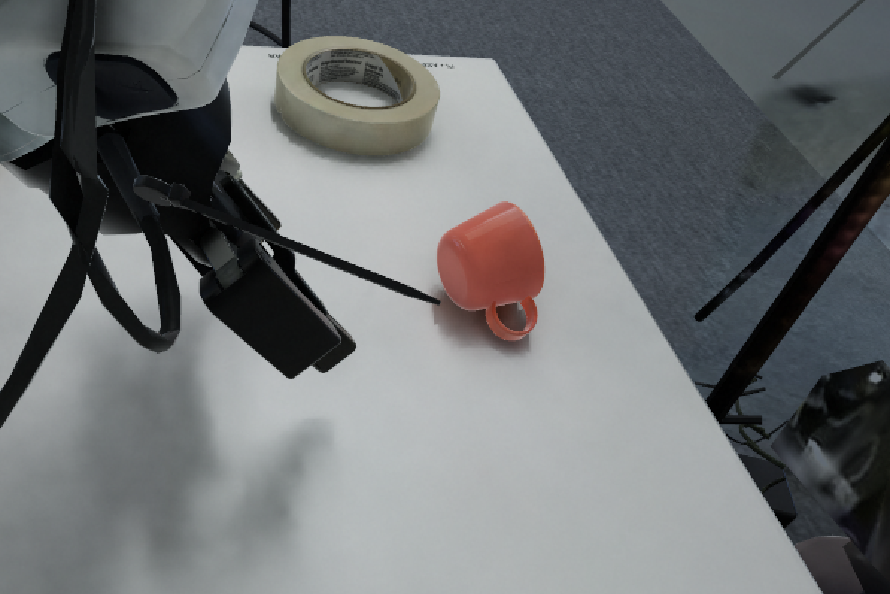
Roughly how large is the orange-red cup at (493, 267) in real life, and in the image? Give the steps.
Actual size ≈ 7.1 cm
Opposite edges: (469, 218), (527, 334)
Size in pixels = √((527 - 469)² + (334 - 218)²) = 130 px
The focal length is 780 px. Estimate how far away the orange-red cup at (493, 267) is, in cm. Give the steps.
Depth = focal length × actual size / size in pixels = 780 × 7.1 / 130 = 42.6 cm
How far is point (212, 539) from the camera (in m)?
0.336
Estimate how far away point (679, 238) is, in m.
1.853
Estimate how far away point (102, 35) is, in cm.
19.0
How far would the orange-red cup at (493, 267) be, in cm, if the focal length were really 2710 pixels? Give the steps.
Depth = focal length × actual size / size in pixels = 2710 × 7.1 / 130 = 148.0 cm
